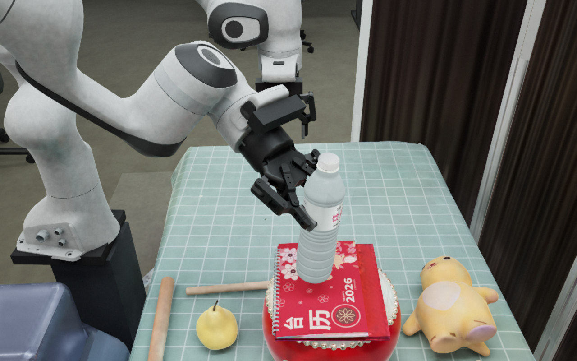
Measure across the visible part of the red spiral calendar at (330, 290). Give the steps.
Real size: about 18.1 cm
Edges: (273, 291), (381, 290)
Size in the image = sqrt((381 - 273)^2 + (291 - 290)^2) = 108 px
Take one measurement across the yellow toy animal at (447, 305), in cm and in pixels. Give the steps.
Real size: about 13.2 cm
Edges: (419, 296), (493, 321)
Size in the image = sqrt((493 - 419)^2 + (321 - 296)^2) = 78 px
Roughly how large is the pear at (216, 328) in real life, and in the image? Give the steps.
Real size: about 7.3 cm
Edges: (202, 343), (232, 313)
Size in the image = sqrt((232 - 202)^2 + (343 - 313)^2) = 42 px
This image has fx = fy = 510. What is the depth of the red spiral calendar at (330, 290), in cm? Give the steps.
Depth = focal length * real size / size in the image = 510 * 18.1 / 108 = 85.5 cm
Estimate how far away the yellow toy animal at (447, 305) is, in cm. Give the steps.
Depth = focal length * real size / size in the image = 510 * 13.2 / 78 = 86.3 cm
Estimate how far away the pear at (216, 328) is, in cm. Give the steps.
Depth = focal length * real size / size in the image = 510 * 7.3 / 42 = 88.6 cm
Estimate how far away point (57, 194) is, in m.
1.065
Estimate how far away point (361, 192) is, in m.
1.339
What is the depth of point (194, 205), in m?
1.306
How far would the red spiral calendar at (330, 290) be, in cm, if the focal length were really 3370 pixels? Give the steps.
Depth = focal length * real size / size in the image = 3370 * 18.1 / 108 = 564.8 cm
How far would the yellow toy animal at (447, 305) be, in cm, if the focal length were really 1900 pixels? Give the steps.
Depth = focal length * real size / size in the image = 1900 * 13.2 / 78 = 321.5 cm
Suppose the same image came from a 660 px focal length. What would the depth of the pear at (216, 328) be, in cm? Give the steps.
Depth = focal length * real size / size in the image = 660 * 7.3 / 42 = 114.7 cm
